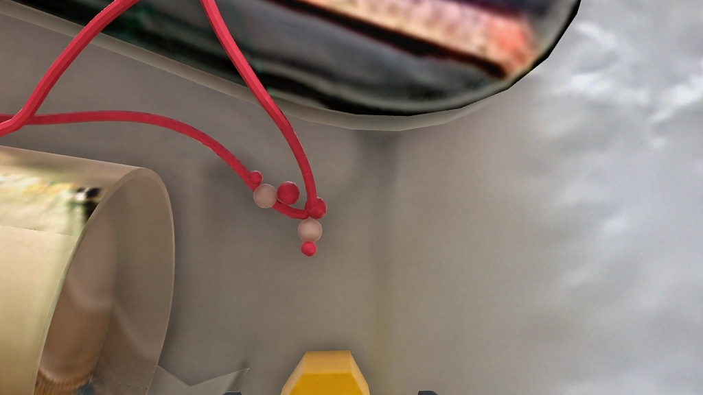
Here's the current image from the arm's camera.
What's the left-right and up-down distance between where the gripper is pointing and the red cord? -> left: 5.2 cm; up: 5.4 cm
Pixel (269,193) is the target. How far do I shift sideways and vertically to align? -> left: 1.2 cm; up: 3.7 cm
in my own camera frame should I move up or down so I'm pointing straight at pixel (120,50) -> up
